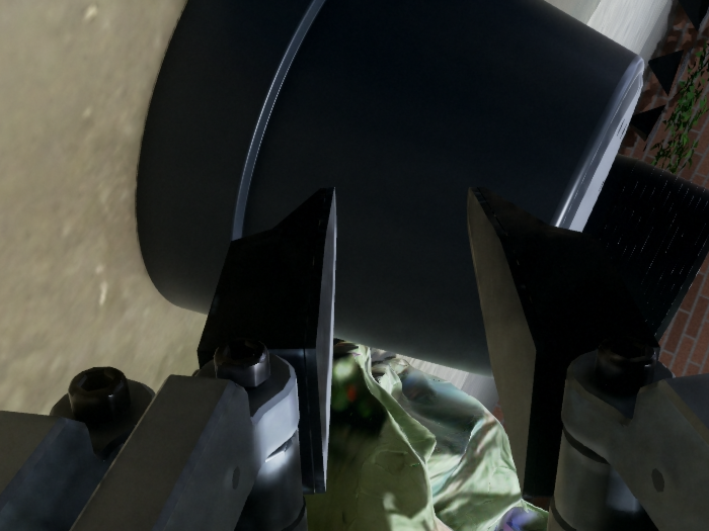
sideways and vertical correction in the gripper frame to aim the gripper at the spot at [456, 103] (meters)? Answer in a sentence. The sideways and vertical offset from the gripper's axis to the spot at [456, 103] is 0.028 m right and 0.033 m down.
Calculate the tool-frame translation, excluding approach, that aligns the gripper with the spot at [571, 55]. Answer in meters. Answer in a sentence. It's 0.074 m right and 0.021 m down in the gripper's frame.
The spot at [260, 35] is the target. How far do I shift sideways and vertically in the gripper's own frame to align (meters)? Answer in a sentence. Aligning the claw with the spot at [260, 35] in the tool frame takes 0.044 m left and 0.012 m down.
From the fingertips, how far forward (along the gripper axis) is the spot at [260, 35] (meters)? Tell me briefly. 0.177 m or so.
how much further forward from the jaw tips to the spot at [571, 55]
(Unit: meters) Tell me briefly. Approx. 0.189 m.
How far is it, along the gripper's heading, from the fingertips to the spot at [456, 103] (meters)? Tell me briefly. About 0.166 m along the axis.
